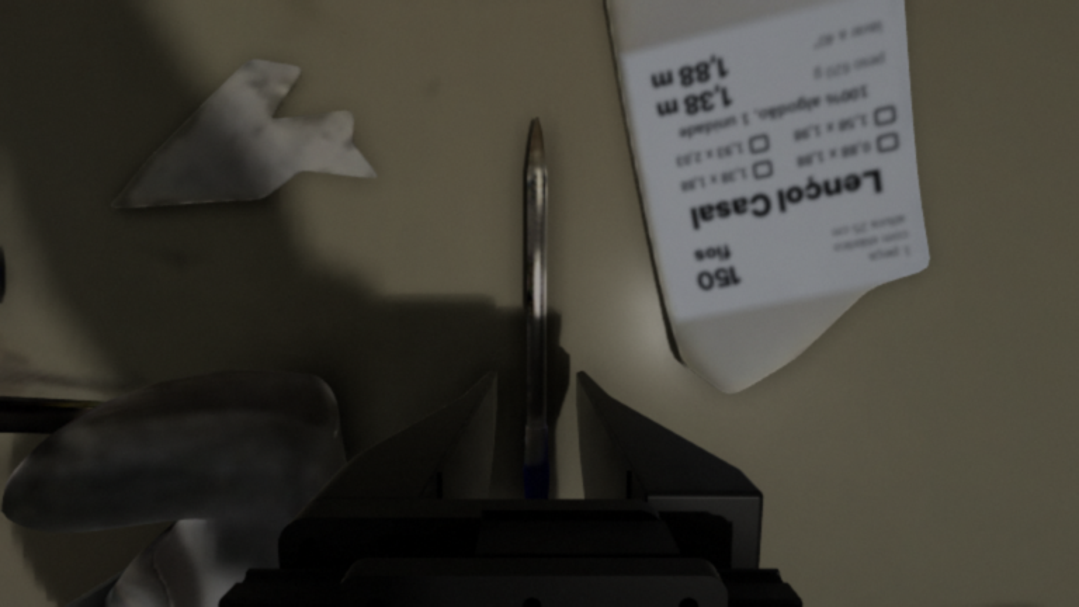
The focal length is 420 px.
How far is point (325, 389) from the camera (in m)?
0.153
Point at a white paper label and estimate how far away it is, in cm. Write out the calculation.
Position in the image: (825, 159)
Edges: (642, 199), (917, 172)
Size in the image = √((917 − 642)² + (199 − 172)²) = 276 px
Physical size ≈ 9.7 cm
Distance = focal length × physical size ÷ size in the image = 420 × 9.7 ÷ 276 = 14.8 cm
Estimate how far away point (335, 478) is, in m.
0.076
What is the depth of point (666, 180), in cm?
14.8
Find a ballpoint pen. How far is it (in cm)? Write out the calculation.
Position in the image: (533, 253)
Edges: (537, 116), (537, 429)
Size in the image = 429 − 116 = 313 px
Physical size ≈ 11.1 cm
Distance = focal length × physical size ÷ size in the image = 420 × 11.1 ÷ 313 = 14.9 cm
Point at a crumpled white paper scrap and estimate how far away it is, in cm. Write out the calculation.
Position in the image: (233, 132)
Edges: (224, 82), (246, 200)
Size in the image = √((246 − 224)² + (200 − 82)²) = 120 px
Physical size ≈ 4.0 cm
Distance = focal length × physical size ÷ size in the image = 420 × 4.0 ÷ 120 = 14.0 cm
